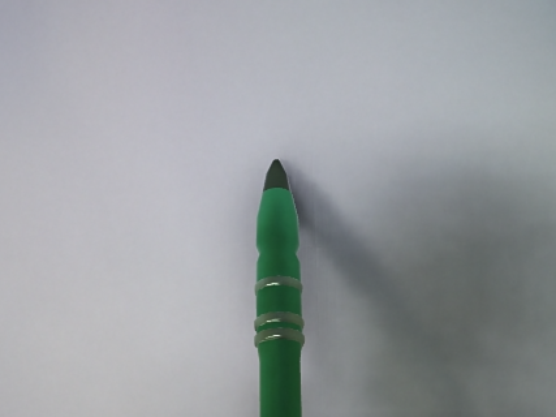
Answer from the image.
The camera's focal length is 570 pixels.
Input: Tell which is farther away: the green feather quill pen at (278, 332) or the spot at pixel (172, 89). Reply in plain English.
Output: Seen from the camera, of the green feather quill pen at (278, 332) and the spot at pixel (172, 89) the further one is the spot at pixel (172, 89).
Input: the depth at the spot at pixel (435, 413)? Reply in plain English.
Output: From the lens, the spot at pixel (435, 413) is about 0.131 m away.
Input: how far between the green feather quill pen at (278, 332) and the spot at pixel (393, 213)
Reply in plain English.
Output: The direct distance between the green feather quill pen at (278, 332) and the spot at pixel (393, 213) works out to 0.039 m.
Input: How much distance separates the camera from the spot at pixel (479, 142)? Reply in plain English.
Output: The spot at pixel (479, 142) lies at roughly 0.111 m from the camera.
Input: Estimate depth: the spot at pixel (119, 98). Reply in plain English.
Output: The range from the camera to the spot at pixel (119, 98) is 0.132 m.
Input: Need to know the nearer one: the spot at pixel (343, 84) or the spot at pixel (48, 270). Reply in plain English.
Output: The nearer to the camera, of the spot at pixel (343, 84) and the spot at pixel (48, 270), is the spot at pixel (343, 84).
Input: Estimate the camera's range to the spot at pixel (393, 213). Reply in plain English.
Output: From the viewpoint of this photo, the spot at pixel (393, 213) is 0.120 m away.
